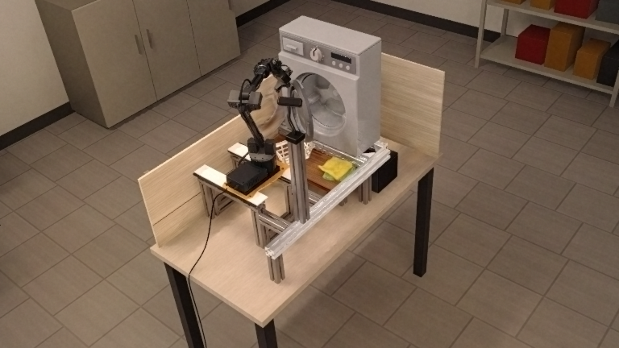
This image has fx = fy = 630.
Given the surface at (416,93) and the surface at (114,292), the farther one from the lens is the surface at (114,292).
Given the yellow cloth seen at (334,170) and the surface at (502,202), the farther one from the lens is the surface at (502,202).
As the crow flies, the yellow cloth seen at (334,170) to the washing machine seen at (355,83) is 0.4 m.
As the crow flies, the surface at (185,311) to the surface at (281,168) is 0.7 m.
As far as I can tell, the washing machine seen at (355,83) is 2.2 m from the camera.
Measured from the camera, the surface at (281,168) is 2.3 m away.
A straight line from the surface at (239,234) to the surface at (282,163) would be 0.3 m long.
